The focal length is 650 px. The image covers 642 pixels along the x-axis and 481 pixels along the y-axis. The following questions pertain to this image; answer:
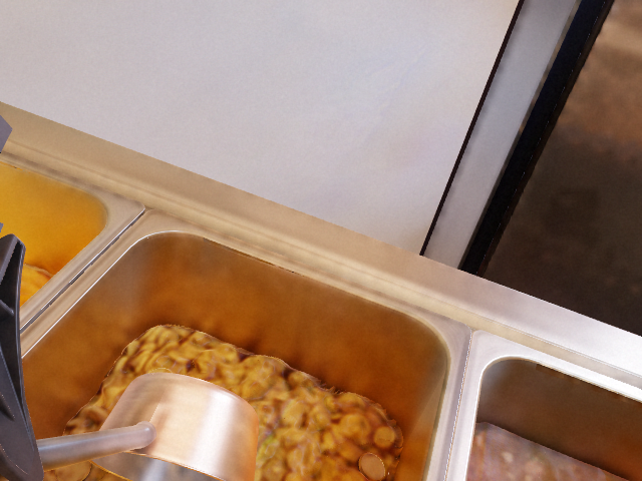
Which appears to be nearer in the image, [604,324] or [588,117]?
[604,324]

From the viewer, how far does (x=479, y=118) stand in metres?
1.355

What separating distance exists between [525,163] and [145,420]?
68.4 centimetres

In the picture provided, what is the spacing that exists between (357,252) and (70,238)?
0.982 feet

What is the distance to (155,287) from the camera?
0.653 meters

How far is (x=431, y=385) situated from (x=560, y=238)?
1.537ft

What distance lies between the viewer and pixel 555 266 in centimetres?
98.7

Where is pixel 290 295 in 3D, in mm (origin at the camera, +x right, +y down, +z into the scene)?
(-29, 53, 630)

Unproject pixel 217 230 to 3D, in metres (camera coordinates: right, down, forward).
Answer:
(-0.101, -0.009, 0.633)

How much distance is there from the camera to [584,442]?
616mm

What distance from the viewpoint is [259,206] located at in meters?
0.661

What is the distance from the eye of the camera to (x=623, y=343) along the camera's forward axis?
0.613 metres

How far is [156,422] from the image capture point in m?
0.431

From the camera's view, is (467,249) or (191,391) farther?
(467,249)

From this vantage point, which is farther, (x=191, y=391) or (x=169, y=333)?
(x=169, y=333)

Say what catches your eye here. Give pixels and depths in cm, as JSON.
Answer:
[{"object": "steel tray", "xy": [500, 382], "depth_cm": 60.0}, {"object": "sausage slice", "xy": [368, 469], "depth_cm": 59.8}]

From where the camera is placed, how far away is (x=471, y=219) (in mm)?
1063

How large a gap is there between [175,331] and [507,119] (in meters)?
0.630
